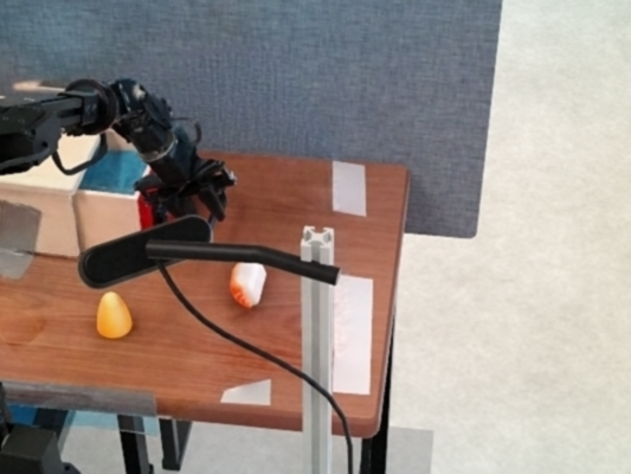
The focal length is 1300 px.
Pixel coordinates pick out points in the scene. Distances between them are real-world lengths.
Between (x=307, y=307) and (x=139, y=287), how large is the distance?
0.537 metres

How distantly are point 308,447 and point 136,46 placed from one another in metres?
0.654

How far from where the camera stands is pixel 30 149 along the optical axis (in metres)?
0.911

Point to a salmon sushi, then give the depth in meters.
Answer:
(255,275), 1.327 meters

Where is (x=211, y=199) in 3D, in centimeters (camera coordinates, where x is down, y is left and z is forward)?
(-3.7, 10.2, 127.3)

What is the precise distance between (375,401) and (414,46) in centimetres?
40.1

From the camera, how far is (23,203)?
1.351 m

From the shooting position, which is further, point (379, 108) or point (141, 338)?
point (379, 108)

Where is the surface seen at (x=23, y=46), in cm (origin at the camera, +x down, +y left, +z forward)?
(-21.5, 33.1, 147.3)

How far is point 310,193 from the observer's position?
146.7 centimetres

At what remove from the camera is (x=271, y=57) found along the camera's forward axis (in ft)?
4.714

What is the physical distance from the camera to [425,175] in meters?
1.520

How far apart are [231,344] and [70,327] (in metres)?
0.165

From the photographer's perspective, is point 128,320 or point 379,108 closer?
point 128,320

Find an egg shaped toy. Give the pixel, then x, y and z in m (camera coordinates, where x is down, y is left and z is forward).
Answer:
(110, 305), at (0.067, 0.202, 1.281)

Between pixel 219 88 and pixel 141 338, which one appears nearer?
pixel 141 338

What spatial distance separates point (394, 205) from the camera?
57.17 inches

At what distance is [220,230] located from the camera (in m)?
1.421

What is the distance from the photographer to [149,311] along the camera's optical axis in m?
1.330
